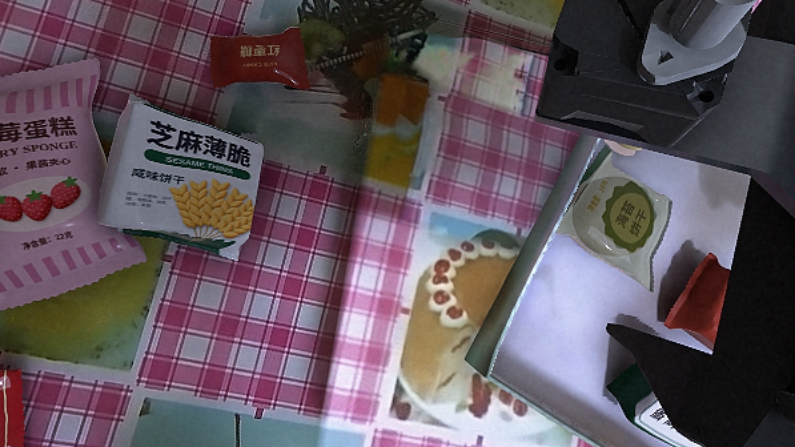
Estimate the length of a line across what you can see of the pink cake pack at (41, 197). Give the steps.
True span: about 10.3 cm
Opposite edges: (12, 74), (65, 292)
Apparent span = sqrt((65 - 12)^2 + (292 - 74)^2) = 224 px
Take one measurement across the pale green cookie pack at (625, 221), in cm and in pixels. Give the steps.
True span: about 5.4 cm
Opposite edges: (601, 260), (647, 186)
Apparent span = sqrt((647 - 601)^2 + (260 - 186)^2) = 87 px
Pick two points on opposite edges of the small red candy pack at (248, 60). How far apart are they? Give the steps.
True span: about 5.1 cm
Opposite edges: (210, 63), (304, 57)
Apparent span = sqrt((304 - 210)^2 + (63 - 57)^2) = 94 px
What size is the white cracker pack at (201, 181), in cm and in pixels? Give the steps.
True span: about 6.7 cm
Opposite edges: (108, 159), (255, 195)
Apparent span = sqrt((255 - 108)^2 + (195 - 159)^2) = 151 px
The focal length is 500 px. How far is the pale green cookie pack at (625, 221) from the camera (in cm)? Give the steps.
Distance = focal length * true span / apparent span = 500 * 5.4 / 87 = 31.0 cm
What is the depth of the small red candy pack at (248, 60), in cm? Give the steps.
Distance = focal length * true span / apparent span = 500 * 5.1 / 94 = 27.1 cm
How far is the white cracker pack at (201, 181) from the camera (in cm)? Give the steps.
Distance = focal length * true span / apparent span = 500 * 6.7 / 151 = 22.2 cm
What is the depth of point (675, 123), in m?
0.080
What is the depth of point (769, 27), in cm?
13.3
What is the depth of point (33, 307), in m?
0.239
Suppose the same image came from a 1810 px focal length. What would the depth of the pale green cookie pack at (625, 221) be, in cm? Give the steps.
Distance = focal length * true span / apparent span = 1810 * 5.4 / 87 = 112.3 cm
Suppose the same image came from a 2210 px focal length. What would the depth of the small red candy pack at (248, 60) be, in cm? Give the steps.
Distance = focal length * true span / apparent span = 2210 * 5.1 / 94 = 119.9 cm
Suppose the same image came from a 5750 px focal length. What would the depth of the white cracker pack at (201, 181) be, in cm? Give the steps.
Distance = focal length * true span / apparent span = 5750 * 6.7 / 151 = 255.1 cm
